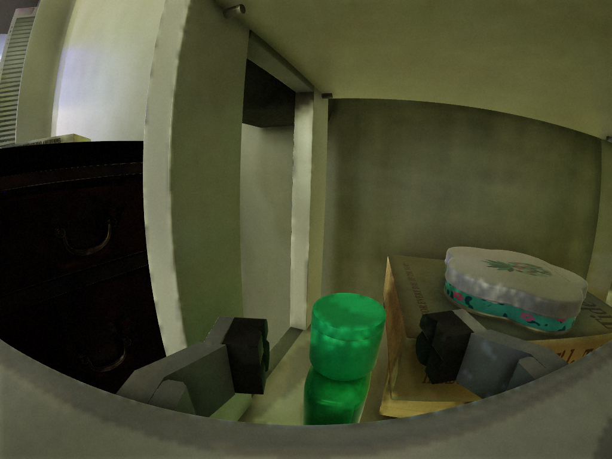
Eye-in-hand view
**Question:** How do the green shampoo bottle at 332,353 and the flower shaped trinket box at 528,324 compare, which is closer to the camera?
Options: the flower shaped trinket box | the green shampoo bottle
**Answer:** the green shampoo bottle

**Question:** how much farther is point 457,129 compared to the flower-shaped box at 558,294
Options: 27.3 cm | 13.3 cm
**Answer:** 13.3 cm

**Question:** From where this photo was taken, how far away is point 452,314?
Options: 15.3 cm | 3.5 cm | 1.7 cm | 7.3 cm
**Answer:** 7.3 cm

